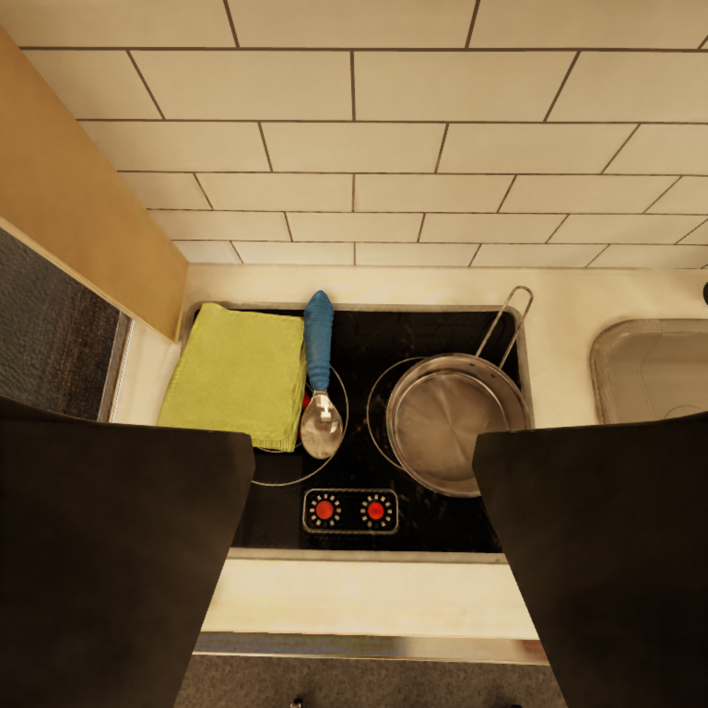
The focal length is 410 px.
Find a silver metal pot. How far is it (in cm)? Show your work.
Position in the image: (447, 411)
Opposite edges: (411, 476), (521, 327)
Size in the image = √((521 − 411)² + (476 − 327)²) = 185 px
True size ≈ 13.2 cm
Depth = focal length × true size / size in the image = 410 × 13.2 / 185 = 29.3 cm
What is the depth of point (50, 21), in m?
0.165
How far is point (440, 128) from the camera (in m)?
0.211
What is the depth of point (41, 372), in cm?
41.7
